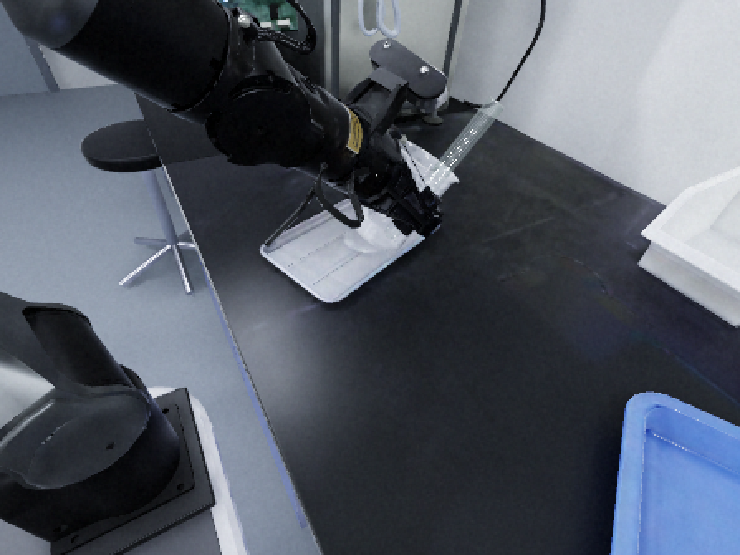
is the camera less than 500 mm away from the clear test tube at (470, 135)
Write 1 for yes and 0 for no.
1
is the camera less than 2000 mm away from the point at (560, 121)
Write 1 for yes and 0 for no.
1
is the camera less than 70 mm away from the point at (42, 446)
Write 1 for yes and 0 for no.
0
